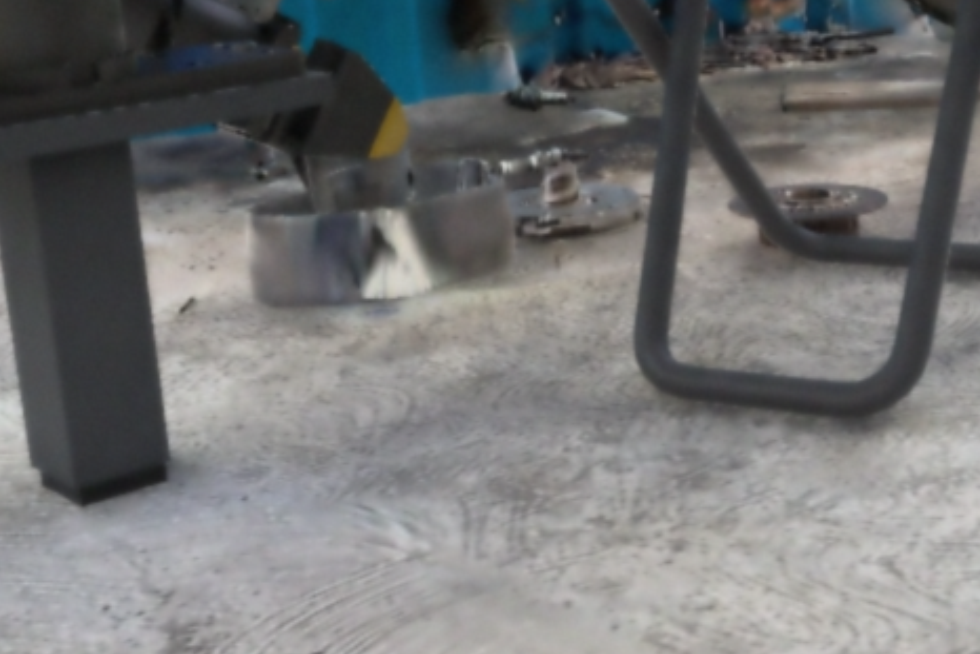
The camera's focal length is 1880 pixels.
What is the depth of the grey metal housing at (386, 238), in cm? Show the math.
Actual size ~ 14.9 cm
Endpoints: (250, 271), (508, 209)
Apparent size = sqrt((508 - 250)**2 + (271 - 209)**2) = 265 px
Depth = focal length * actual size / apparent size = 1880 * 14.9 / 265 = 105.7 cm
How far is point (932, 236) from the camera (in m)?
0.807
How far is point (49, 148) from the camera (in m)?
0.701
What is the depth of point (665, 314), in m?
0.850
